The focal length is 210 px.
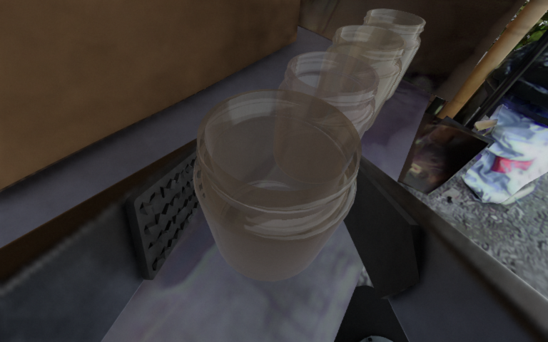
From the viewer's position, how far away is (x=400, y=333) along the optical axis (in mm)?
662

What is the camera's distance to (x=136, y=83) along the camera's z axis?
163 millimetres

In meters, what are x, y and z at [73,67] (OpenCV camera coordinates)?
(-0.126, -0.065, 0.129)

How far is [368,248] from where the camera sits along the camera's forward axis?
0.062 m

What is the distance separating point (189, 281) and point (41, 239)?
9.4cm

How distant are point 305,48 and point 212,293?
0.323 meters

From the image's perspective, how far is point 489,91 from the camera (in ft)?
3.343

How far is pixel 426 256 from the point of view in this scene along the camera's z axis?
0.139 ft

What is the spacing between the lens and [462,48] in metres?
0.212

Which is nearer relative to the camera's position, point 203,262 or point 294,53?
point 203,262

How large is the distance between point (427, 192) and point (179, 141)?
3.392ft

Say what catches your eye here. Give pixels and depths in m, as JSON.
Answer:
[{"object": "jar", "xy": [265, 226], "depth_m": 0.056}]

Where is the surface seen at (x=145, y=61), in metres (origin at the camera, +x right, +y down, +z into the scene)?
(-0.101, -0.086, 0.161)

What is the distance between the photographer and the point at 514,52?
1021 mm

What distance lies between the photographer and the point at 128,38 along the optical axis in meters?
0.145

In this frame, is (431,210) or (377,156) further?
(377,156)

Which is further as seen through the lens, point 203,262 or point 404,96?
point 404,96

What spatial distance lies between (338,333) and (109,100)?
826 mm
